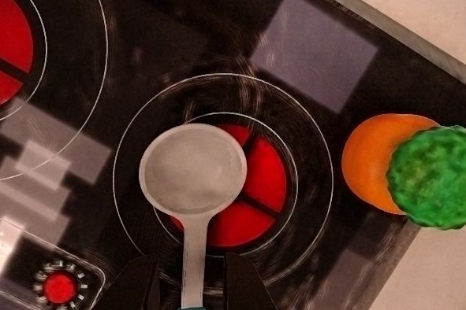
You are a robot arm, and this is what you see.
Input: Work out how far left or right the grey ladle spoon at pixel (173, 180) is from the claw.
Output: 0.8 cm to the left to line up with the grey ladle spoon.
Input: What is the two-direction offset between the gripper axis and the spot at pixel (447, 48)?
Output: The sideways and vertical offset from the gripper's axis to the spot at pixel (447, 48) is 10.3 cm to the right and 8.5 cm up.
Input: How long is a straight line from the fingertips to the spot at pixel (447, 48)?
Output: That's about 13.8 cm.
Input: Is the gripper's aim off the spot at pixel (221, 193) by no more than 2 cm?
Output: No.
